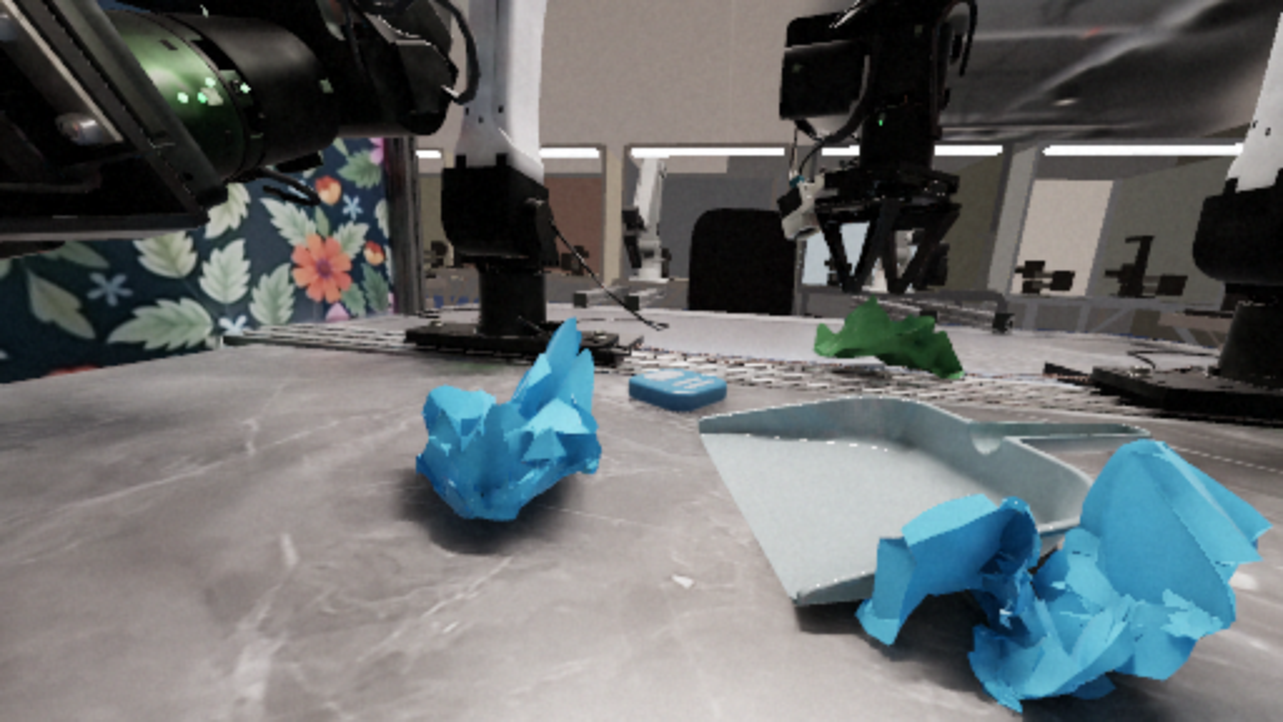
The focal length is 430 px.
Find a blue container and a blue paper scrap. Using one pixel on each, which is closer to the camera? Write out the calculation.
Blue container: pixel (695, 397), depth ≈ 27.7 cm
Blue paper scrap: pixel (1138, 522), depth ≈ 10.4 cm
Comparison: 10.4 < 27.7
Answer: blue paper scrap
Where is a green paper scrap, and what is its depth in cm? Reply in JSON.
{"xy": [898, 337], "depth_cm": 37.0}
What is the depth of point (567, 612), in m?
0.12
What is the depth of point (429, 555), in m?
0.14
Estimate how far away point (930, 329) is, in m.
0.37
